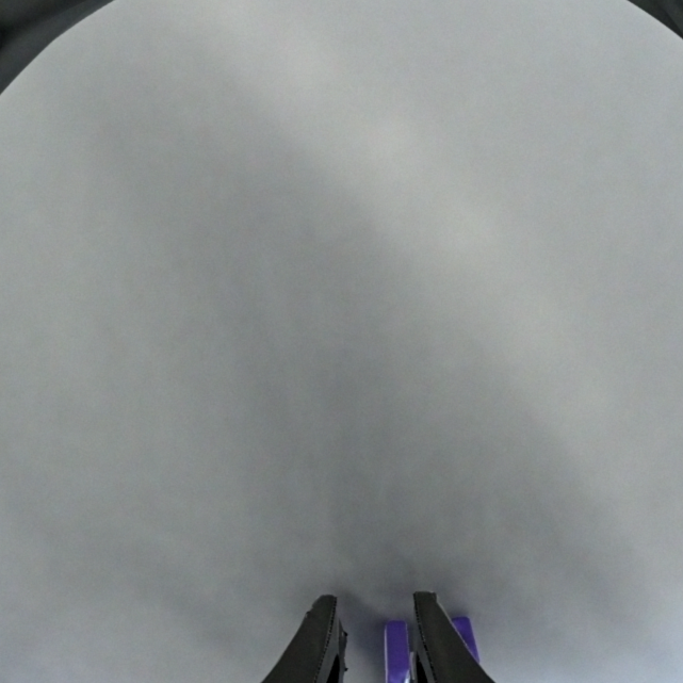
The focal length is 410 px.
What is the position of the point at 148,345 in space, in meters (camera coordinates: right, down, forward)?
(-0.040, 0.001, 0.079)

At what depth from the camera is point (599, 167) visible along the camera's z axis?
0.213 feet

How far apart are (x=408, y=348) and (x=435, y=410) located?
0.014 metres

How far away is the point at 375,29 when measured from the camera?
6.3 centimetres

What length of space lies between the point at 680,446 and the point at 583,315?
0.049 metres

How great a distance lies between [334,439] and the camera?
81 millimetres

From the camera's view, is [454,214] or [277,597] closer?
[454,214]

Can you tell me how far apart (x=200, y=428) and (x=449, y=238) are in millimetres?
63

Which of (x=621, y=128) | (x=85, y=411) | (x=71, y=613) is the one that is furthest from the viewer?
(x=71, y=613)

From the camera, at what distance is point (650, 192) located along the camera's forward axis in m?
0.065

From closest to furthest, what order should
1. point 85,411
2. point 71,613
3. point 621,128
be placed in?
point 621,128 < point 85,411 < point 71,613

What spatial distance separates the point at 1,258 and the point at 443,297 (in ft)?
0.348

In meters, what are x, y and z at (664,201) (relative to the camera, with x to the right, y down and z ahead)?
(0.068, -0.031, 0.065)

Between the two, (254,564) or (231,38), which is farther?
(254,564)

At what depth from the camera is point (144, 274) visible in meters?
0.076

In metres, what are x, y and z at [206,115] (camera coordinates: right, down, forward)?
(-0.027, -0.044, 0.068)

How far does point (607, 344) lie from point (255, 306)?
0.235 feet

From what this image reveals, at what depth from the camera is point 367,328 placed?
75 millimetres

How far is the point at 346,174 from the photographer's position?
0.228ft

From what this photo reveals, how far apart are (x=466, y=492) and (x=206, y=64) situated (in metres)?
0.105

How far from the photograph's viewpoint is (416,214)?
7.0 centimetres

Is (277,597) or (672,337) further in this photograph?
(277,597)

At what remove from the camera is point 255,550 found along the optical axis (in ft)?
0.293
